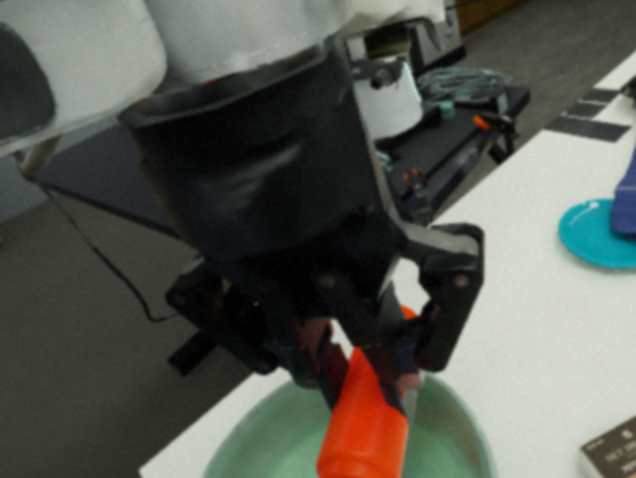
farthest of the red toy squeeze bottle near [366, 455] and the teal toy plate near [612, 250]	The teal toy plate.
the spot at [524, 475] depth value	322 mm.
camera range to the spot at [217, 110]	123 mm.
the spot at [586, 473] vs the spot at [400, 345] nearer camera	The spot at [400, 345].
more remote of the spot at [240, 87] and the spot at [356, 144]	The spot at [356, 144].
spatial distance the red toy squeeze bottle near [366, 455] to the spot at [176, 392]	1513 mm.
